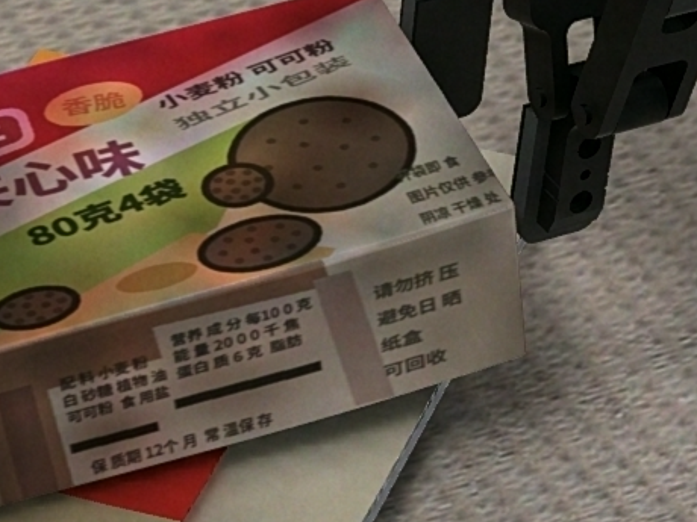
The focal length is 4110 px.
distance camera the spot at x=361, y=410
=> Roughly 97.9 centimeters
Distance between the spot at x=452, y=15 and the spot at x=446, y=139 please
=> Roughly 4.7 centimeters
Please compute the straight-line distance between the spot at x=511, y=345 and the spot at x=112, y=0.
=> Roughly 21.1 centimeters
